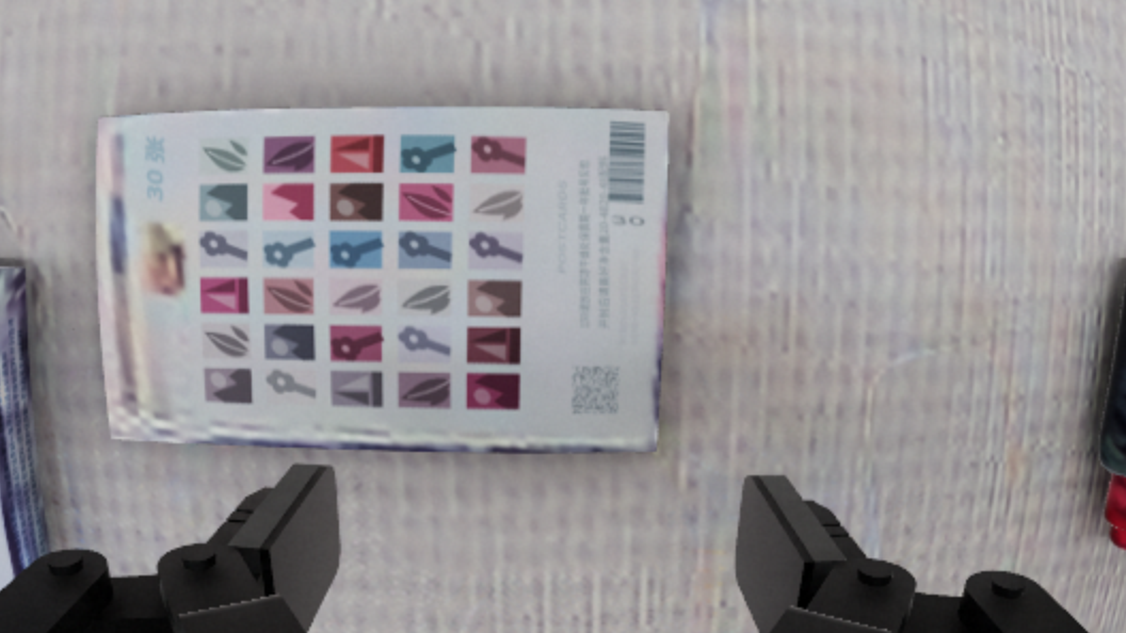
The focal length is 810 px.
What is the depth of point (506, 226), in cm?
22.1
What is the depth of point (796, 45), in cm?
23.5
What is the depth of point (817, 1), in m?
0.234
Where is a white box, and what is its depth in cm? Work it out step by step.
Pixel: (549, 327)
Edges: (382, 106), (382, 451)
Span in pixels = 451 - 106 = 345 px
Real span ≈ 9.7 cm
Depth = focal length × real span / span in pixels = 810 × 9.7 / 345 = 22.8 cm
